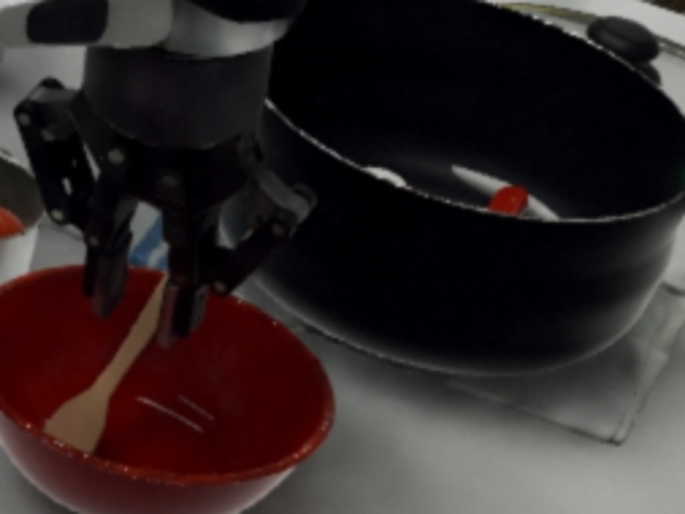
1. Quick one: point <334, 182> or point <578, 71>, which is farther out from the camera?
point <578, 71>
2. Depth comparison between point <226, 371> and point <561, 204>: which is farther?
point <561, 204>
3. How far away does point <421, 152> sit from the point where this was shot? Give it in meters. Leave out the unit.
1.45
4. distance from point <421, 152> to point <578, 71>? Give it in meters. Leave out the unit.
0.10
